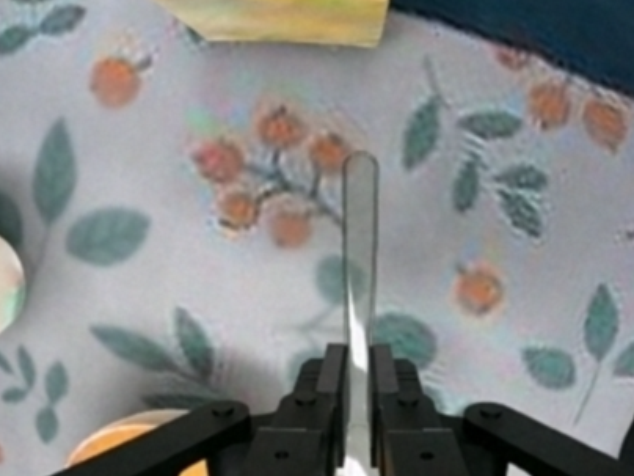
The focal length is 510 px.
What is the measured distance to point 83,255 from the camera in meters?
0.230

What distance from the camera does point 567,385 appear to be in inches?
8.75

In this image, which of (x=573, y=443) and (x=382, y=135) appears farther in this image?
(x=382, y=135)

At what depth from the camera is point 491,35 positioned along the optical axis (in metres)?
0.202

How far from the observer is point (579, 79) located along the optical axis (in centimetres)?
20.1

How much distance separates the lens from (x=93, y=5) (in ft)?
0.694

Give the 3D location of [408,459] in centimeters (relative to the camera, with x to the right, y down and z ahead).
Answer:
(1.5, 3.6, 7.8)

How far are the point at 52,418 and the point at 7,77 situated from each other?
0.591 ft

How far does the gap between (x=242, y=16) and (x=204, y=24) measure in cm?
2.0

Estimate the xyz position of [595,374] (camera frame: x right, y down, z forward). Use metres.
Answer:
(0.137, 0.064, 0.220)

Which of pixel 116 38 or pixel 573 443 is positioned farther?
pixel 116 38

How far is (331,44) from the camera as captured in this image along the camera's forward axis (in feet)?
0.682

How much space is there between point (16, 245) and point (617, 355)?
30.6 cm

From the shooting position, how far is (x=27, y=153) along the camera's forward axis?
0.224 metres

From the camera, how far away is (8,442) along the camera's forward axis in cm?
25.2

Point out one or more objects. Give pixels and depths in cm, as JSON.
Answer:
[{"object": "bowl", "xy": [134, 423], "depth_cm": 18.5}]

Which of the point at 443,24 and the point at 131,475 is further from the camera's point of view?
the point at 443,24

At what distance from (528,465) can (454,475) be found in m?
0.023
